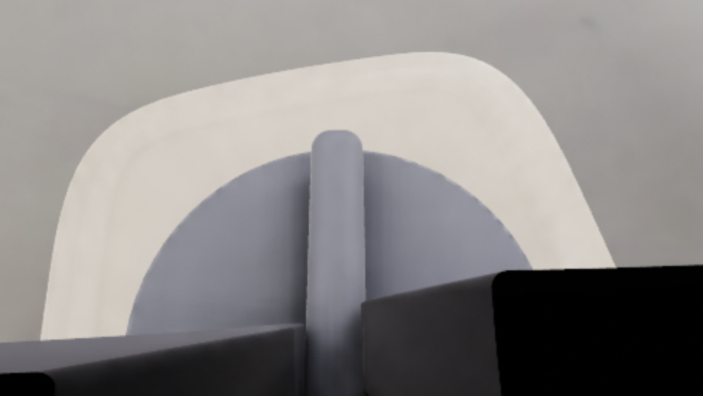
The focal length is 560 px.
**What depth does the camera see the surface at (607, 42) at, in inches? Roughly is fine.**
about 17in

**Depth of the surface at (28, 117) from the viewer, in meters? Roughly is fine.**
about 0.38m

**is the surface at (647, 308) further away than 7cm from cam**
no

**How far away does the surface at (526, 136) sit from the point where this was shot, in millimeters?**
about 188mm

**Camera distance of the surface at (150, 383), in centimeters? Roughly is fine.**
about 2cm

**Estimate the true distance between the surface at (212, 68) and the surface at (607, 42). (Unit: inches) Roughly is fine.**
about 12in

